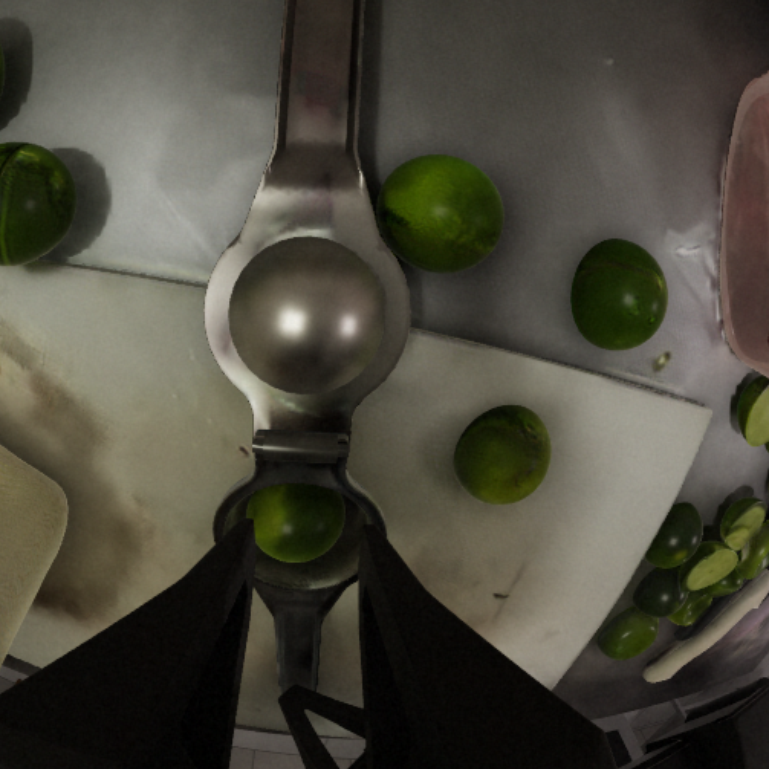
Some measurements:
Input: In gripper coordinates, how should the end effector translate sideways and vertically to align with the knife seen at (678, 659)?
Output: right by 11.2 inches and down by 8.8 inches
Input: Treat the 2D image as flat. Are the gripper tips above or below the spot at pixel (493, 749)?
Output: above
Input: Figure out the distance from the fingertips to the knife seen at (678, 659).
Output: 14.4 inches
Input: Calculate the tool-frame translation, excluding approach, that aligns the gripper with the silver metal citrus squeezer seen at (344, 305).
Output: right by 0.4 inches and up by 1.8 inches
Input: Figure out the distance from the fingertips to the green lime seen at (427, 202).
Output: 4.5 inches
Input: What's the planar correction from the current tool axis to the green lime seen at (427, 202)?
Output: right by 1.5 inches and up by 2.9 inches
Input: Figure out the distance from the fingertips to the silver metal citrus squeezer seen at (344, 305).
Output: 2.5 inches
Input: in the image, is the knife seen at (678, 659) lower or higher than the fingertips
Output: lower
